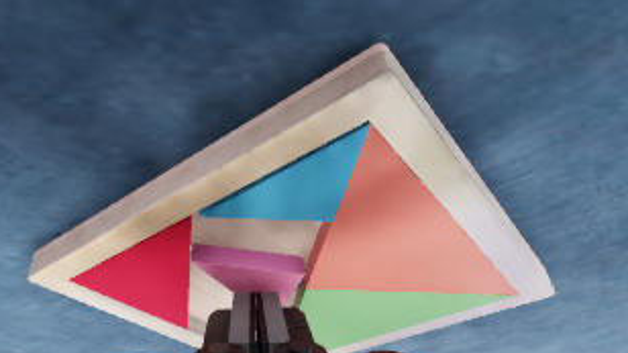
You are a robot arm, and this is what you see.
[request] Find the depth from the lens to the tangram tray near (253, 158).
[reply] 0.108 m.
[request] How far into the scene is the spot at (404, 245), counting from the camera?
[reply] 0.142 m.
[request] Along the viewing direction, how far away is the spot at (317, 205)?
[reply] 0.123 m.
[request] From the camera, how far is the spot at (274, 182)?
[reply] 0.115 m.
